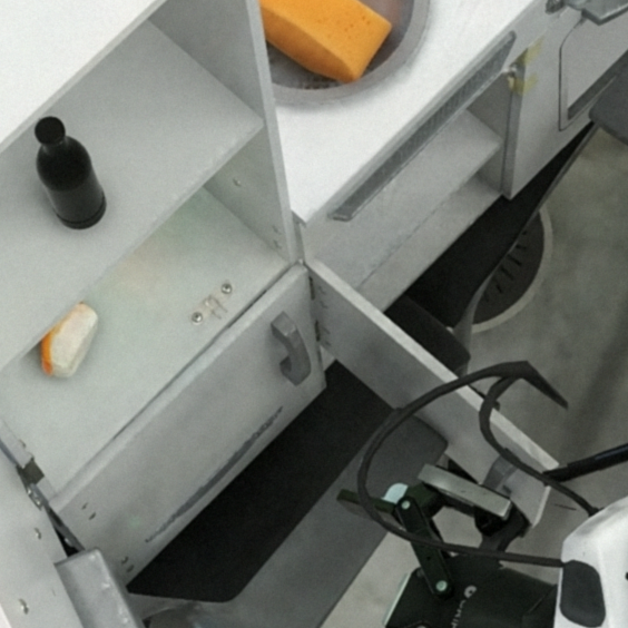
**Question:** Is it the black bottle at pixel <84, 203> or the spot at pixel <464, 454> that's closer to the camera?
**Answer:** the black bottle at pixel <84, 203>

**Question:** Is it the white panel at pixel <80, 609> or the spot at pixel <8, 618> that's closer to the camera?
**Answer:** the spot at pixel <8, 618>

**Question:** Is it the spot at pixel <437, 506> or the spot at pixel <179, 438> that's closer to the camera?
**Answer:** the spot at pixel <437, 506>

**Question:** Is it the spot at pixel <212, 57> or the spot at pixel <427, 62> that's closer to the camera?
**Answer:** the spot at pixel <212, 57>

**Question:** how far away is the spot at pixel <568, 274> from the camera in this shot
**Answer:** roughly 2213 mm

**Question:** what's the real distance the white panel at pixel <80, 609> to the black bottle at pixel <84, 203>
**Answer:** roughly 259 mm

